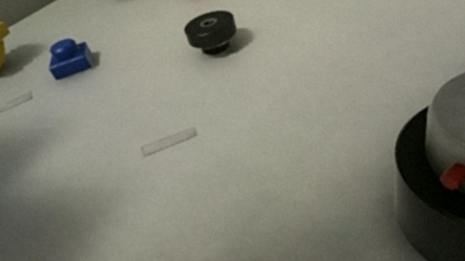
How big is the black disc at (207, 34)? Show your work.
Real size ≈ 3.2 cm
Endpoints: (188, 41), (235, 25)
Apparent size = √((235 - 188)² + (41 - 25)²) = 50 px
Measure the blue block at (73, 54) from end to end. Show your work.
Real size ≈ 3.1 cm
Endpoints: (49, 63), (90, 49)
Apparent size = √((90 - 49)² + (63 - 49)²) = 43 px
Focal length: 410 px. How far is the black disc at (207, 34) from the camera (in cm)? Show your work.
Depth = focal length · real size / apparent size = 410 · 3.2 / 50 = 26.2 cm
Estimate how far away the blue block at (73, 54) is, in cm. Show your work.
Depth = focal length · real size / apparent size = 410 · 3.1 / 43 = 29.6 cm
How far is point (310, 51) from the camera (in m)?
0.242
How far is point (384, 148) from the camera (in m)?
0.171
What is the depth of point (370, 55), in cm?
22.5
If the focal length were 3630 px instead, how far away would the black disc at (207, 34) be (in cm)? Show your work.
Depth = focal length · real size / apparent size = 3630 · 3.2 / 50 = 232.3 cm
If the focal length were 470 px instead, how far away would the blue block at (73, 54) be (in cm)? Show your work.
Depth = focal length · real size / apparent size = 470 · 3.1 / 43 = 33.9 cm
